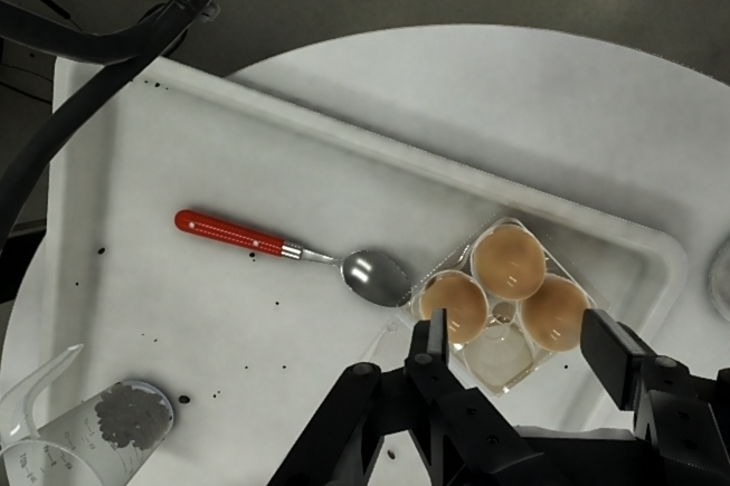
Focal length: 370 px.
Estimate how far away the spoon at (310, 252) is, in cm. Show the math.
Actual size ≈ 16.3 cm
Edge pixels: (214, 216), (410, 290)
Size in pixels = √((410 - 214)² + (290 - 216)²) = 210 px
Depth = focal length · actual size / size in pixels = 370 · 16.3 / 210 = 28.7 cm
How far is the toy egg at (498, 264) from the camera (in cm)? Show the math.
Actual size ≈ 4.4 cm
Edge pixels: (473, 264), (545, 264)
Size in pixels = 545 - 473 = 72 px
Depth = focal length · actual size / size in pixels = 370 · 4.4 / 72 = 22.6 cm
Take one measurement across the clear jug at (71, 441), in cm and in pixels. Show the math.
Actual size ≈ 10.7 cm
Edge pixels: (4, 394), (129, 482)
Size in pixels = √((129 - 4)² + (482 - 394)²) = 153 px
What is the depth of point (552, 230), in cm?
27.7
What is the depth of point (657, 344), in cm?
30.0
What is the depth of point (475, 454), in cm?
7.4
